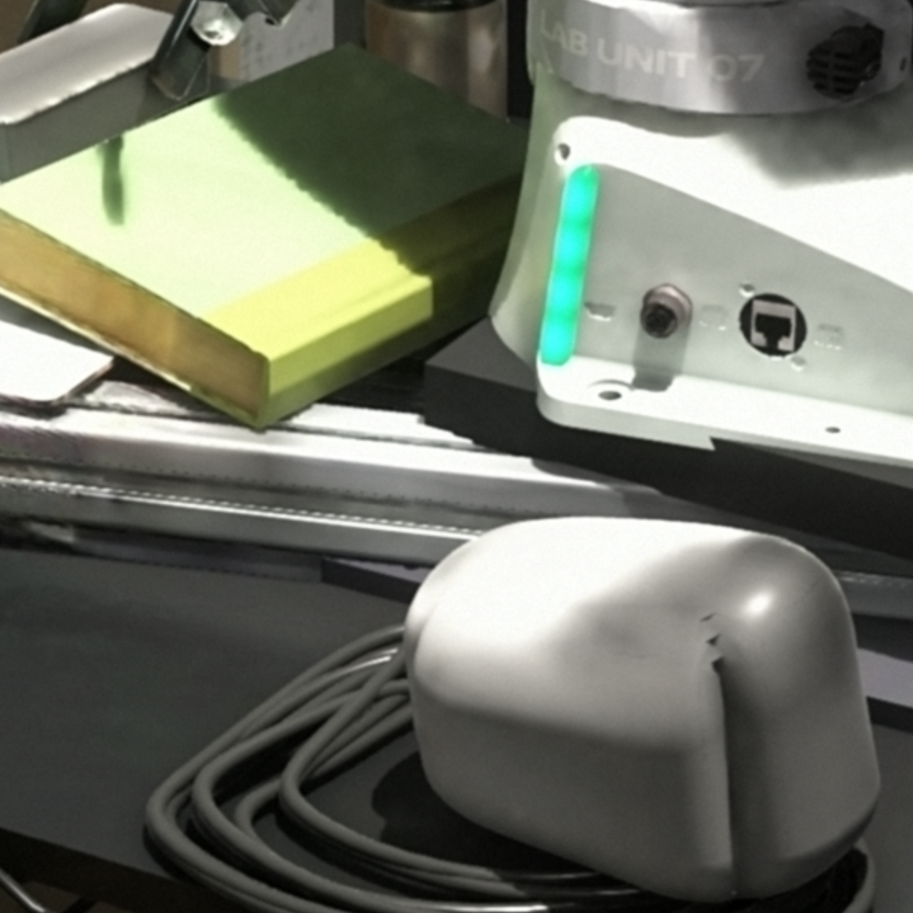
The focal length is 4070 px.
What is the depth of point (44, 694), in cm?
136.6
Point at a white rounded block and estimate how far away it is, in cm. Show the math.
Location: (554, 726)
Edge pixels: (411, 710), (867, 710)
Size in pixels = 867 − 411 = 456 px
Real size ≈ 14.0 cm
Distance from the camera = focal length × real size ÷ size in pixels = 4070 × 14.0 ÷ 456 = 125.0 cm
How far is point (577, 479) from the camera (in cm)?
138.8
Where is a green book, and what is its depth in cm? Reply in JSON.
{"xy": [282, 171], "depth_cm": 151.7}
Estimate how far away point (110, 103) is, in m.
1.631
